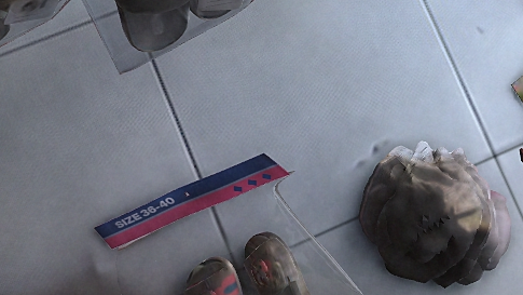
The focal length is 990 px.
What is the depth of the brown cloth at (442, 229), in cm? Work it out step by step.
Physical size ≈ 20.9 cm
Endpoints: (382, 160), (481, 275)
Size in the image = √((481 - 382)² + (275 - 160)²) = 152 px
Depth = focal length × physical size / size in the image = 990 × 20.9 / 152 = 136.1 cm
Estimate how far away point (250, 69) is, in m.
1.428
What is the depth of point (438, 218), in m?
1.315
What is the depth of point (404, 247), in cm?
133.1
